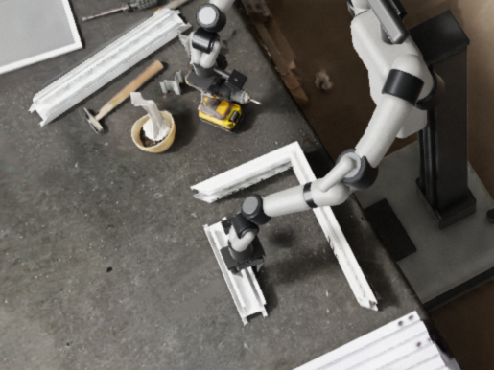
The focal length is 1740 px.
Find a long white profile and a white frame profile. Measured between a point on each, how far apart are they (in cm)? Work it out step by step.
Long white profile: at (67, 89), depth ≈ 474.0 cm
White frame profile: at (237, 174), depth ≈ 453.5 cm
Difference across the image ≈ 52.6 cm
Depth difference = 474.0 - 453.5 = 20.5 cm
Total distance = sqrt(difference across the image^2 + depth difference^2) = sqrt(52.6^2 + 20.5^2) = 56.5 cm
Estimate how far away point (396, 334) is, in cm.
432.5
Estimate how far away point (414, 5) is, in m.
5.810
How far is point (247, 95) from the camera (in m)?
4.465
